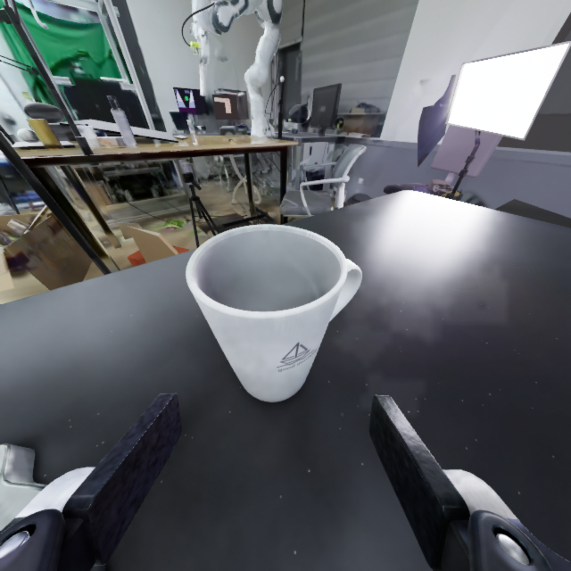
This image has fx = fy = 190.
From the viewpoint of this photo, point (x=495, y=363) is 19cm away.
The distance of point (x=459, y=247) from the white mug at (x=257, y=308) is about 42cm.
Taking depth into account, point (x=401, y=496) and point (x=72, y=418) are 23cm apart.
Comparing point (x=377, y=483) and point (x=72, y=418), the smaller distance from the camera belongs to point (x=377, y=483).
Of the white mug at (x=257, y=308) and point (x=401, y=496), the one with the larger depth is the white mug at (x=257, y=308).
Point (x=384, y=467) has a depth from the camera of 7cm.
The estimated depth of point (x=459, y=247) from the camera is 36cm.
